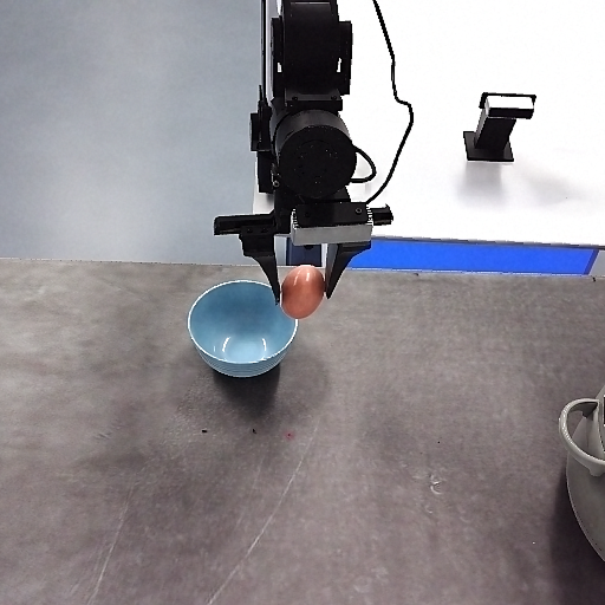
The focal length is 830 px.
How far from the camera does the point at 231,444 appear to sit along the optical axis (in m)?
0.85

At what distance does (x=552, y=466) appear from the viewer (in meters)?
0.85

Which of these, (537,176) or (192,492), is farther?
(537,176)

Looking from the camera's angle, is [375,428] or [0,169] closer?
[375,428]

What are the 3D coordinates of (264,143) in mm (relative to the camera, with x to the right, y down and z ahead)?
(-46, -191, 995)

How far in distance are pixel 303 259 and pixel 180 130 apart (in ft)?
2.46

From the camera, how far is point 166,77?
2602mm

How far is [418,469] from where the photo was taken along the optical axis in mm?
845

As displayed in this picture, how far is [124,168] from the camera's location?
230.1 centimetres

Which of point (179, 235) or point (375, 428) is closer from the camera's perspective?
point (375, 428)

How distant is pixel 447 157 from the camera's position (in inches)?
45.98

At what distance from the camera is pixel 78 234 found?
6.956 ft

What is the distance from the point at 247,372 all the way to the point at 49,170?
160.7cm

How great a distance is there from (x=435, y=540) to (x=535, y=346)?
0.922 feet

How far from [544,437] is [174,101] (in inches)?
75.65

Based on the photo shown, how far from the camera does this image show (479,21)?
139.1 centimetres

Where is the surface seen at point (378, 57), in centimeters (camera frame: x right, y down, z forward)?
(12.1, -38.9, 131.4)
